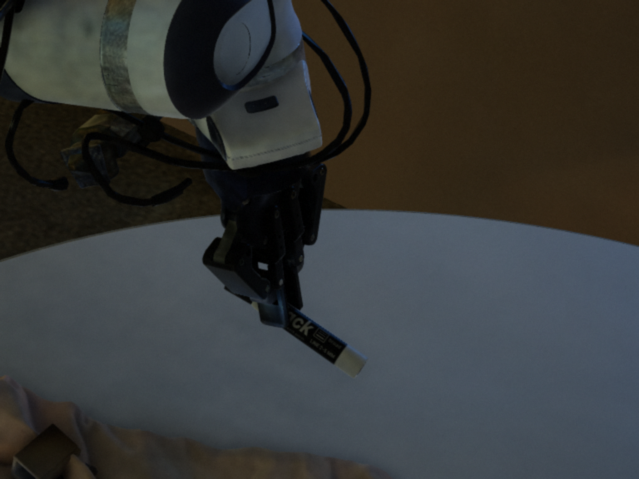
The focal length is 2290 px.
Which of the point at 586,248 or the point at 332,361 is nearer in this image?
the point at 332,361

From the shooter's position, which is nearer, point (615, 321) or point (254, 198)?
point (254, 198)

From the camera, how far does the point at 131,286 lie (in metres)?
1.733

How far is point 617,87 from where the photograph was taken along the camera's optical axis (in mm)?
2799

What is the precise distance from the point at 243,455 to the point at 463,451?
0.175 m

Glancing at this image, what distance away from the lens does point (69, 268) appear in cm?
173.4

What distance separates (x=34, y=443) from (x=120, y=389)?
0.395 feet

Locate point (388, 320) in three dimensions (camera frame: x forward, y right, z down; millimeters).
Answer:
(1770, 53, 63)

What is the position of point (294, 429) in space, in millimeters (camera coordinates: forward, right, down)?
(1650, -18, 137)

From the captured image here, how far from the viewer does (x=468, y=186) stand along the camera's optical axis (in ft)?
9.728

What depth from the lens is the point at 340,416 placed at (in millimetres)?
1672

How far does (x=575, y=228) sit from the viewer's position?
115.29 inches

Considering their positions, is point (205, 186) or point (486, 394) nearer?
point (486, 394)

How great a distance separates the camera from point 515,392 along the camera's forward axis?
1.737 m

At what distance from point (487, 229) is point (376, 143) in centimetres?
110.8

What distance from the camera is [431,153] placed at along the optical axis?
2964 millimetres

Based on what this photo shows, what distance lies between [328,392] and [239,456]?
0.118m

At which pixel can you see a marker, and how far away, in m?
(344, 353), 1.632 m
